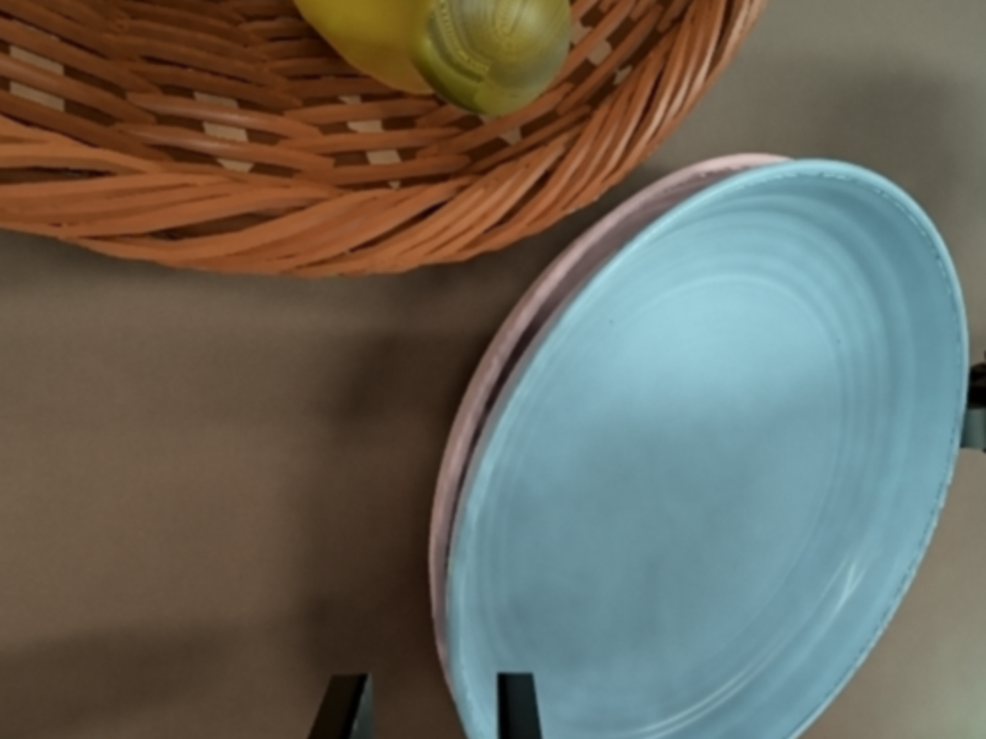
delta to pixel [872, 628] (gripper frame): Right: 14.7cm, down: 3.7cm, forward: 14.0cm.
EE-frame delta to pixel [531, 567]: Right: 2.3cm, up: 0.6cm, forward: 7.7cm.
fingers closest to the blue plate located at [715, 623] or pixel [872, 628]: The blue plate located at [715, 623].
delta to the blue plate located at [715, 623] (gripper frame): Right: 8.8cm, down: 3.0cm, forward: 12.6cm.
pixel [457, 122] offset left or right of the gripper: Right: 0.4cm.
